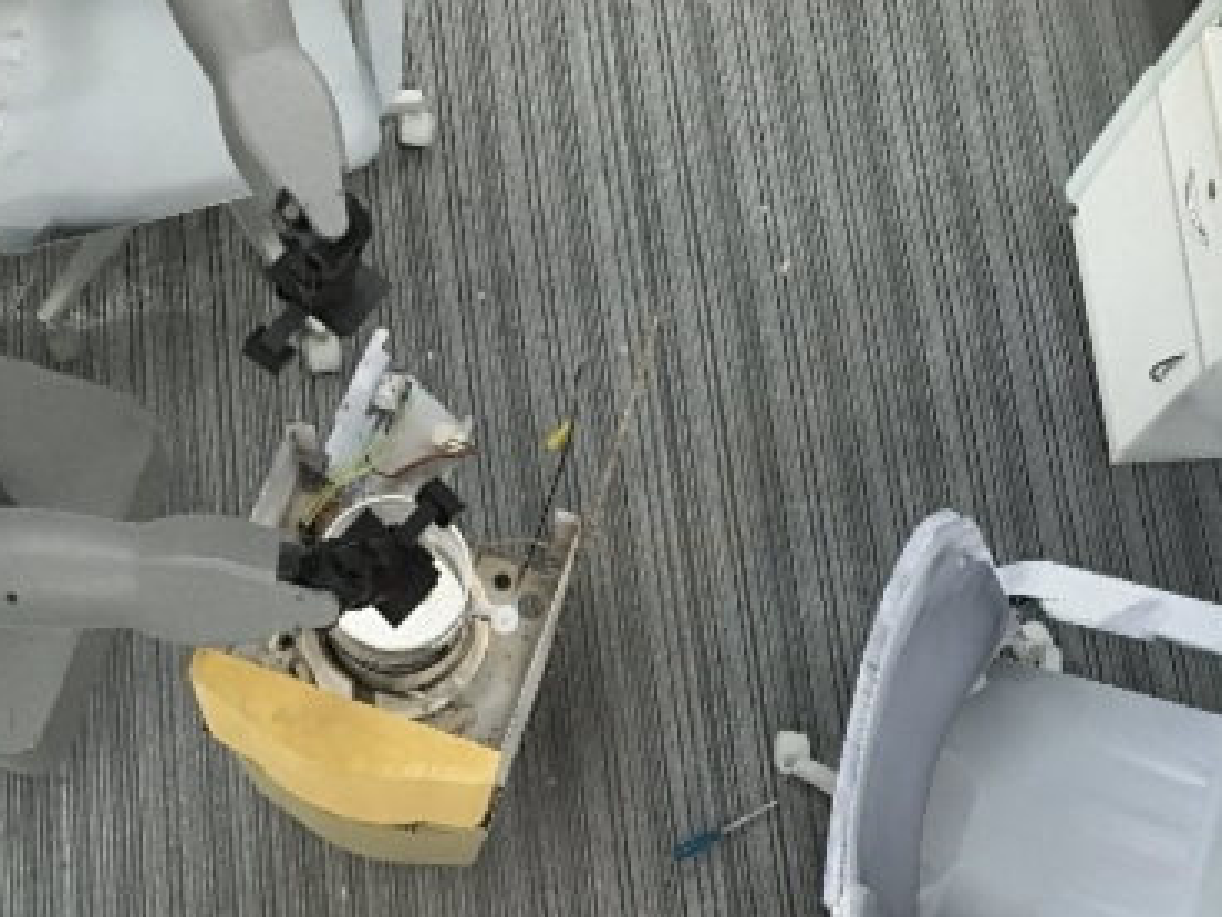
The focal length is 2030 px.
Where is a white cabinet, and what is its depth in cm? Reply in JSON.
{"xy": [1143, 280], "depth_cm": 276.3}
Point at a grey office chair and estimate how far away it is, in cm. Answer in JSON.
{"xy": [1011, 852], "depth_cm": 237.8}
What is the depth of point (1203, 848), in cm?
237.9
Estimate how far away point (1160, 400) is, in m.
2.73
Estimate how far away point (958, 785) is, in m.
2.40
